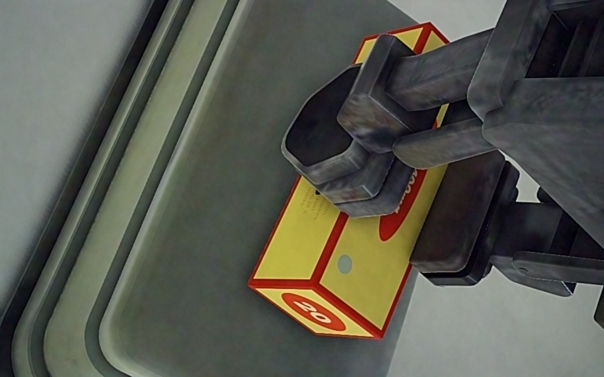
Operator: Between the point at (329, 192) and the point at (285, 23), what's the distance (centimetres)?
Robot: 8.2 centimeters
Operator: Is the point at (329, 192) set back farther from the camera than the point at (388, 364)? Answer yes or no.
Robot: No
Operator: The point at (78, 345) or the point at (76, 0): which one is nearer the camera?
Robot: The point at (78, 345)
